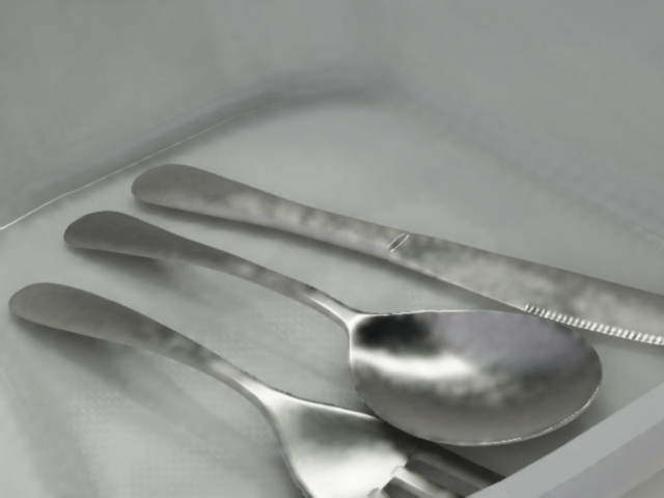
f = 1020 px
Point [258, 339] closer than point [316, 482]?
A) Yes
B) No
B
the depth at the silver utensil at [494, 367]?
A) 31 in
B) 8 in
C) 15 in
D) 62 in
B
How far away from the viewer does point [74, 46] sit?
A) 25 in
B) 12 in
B
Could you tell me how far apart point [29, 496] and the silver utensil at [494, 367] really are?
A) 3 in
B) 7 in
A
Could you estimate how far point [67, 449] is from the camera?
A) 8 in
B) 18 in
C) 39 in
A
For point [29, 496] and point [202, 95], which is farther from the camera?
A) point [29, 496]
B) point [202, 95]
B
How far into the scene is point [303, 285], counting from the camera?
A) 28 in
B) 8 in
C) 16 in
B
